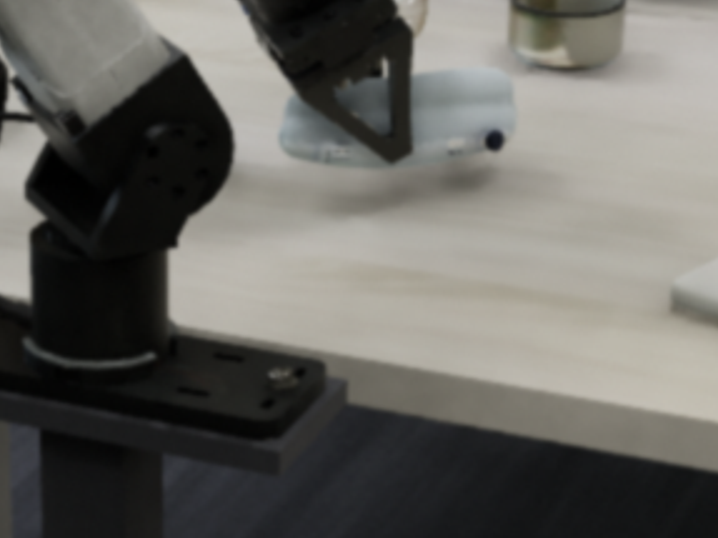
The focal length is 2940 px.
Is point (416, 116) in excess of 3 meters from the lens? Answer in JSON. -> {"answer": false}
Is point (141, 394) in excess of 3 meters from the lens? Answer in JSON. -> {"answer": false}
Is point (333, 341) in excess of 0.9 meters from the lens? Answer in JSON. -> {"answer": true}
